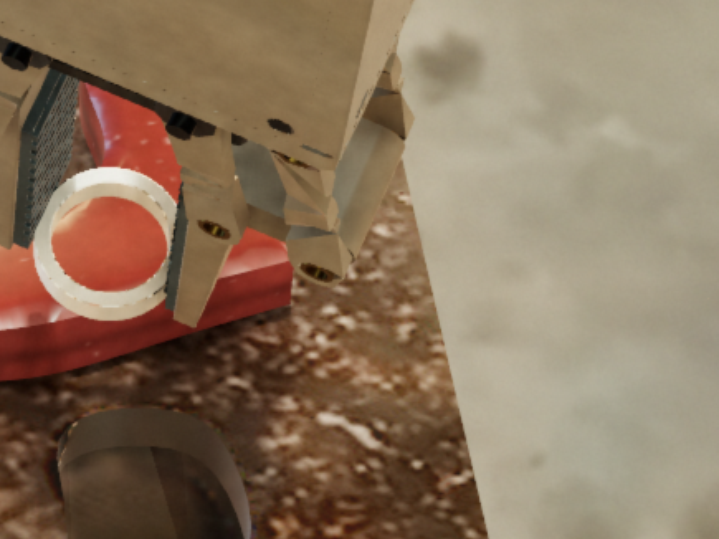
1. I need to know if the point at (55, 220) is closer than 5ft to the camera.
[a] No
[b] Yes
b
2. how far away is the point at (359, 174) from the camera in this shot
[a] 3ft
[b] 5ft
a
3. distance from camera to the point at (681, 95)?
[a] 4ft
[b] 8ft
b
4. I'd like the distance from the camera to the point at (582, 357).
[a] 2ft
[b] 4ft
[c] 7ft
c
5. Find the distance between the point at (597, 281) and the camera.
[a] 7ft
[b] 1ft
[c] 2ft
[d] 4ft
a
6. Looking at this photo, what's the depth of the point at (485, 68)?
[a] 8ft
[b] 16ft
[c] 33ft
a
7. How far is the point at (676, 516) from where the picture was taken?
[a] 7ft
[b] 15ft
a
